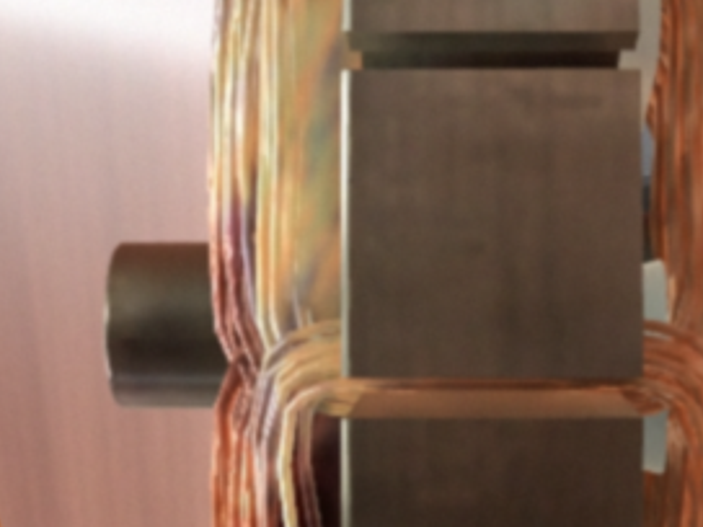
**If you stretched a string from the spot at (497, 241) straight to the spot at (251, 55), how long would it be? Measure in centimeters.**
It comes to 2.2 cm.

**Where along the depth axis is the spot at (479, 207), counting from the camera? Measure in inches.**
Depth: 3.0 in.

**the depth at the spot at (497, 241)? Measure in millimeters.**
Roughly 77 mm.

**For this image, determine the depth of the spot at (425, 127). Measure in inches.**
It's about 3.1 in away.

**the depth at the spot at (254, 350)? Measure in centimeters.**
It's 9.2 cm away.

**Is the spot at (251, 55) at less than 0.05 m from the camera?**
No.

